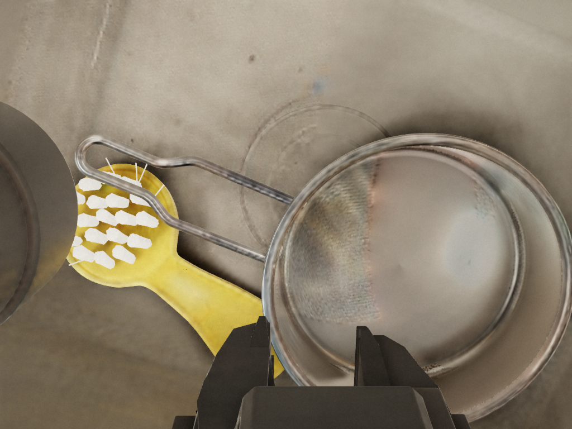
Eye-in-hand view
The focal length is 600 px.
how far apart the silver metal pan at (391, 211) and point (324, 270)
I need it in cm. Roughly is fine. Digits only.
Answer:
3
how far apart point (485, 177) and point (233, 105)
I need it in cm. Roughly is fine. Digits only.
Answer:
9
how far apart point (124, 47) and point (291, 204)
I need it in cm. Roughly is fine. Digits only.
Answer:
8
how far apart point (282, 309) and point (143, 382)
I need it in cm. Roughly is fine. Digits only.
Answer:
5
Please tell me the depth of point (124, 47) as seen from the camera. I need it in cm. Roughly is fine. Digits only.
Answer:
20
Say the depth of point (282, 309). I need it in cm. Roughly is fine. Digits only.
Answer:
21
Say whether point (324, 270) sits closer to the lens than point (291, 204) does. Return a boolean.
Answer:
False
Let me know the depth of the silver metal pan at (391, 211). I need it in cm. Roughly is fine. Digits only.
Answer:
21
